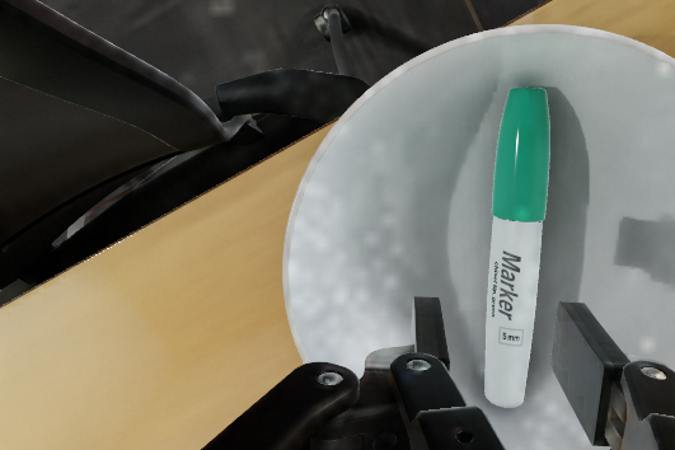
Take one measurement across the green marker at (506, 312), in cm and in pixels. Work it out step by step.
True size ≈ 2.1 cm
Endpoints: (486, 311), (535, 314)
Size in the image = √((535 − 486)² + (314 − 311)²) = 49 px
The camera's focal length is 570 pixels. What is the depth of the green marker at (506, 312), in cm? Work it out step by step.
Depth = focal length × true size / size in the image = 570 × 2.1 / 49 = 24.4 cm
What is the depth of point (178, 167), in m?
0.61
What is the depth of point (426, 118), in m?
0.24
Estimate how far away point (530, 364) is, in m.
0.27
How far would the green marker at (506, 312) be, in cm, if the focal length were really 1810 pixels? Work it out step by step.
Depth = focal length × true size / size in the image = 1810 × 2.1 / 49 = 77.6 cm
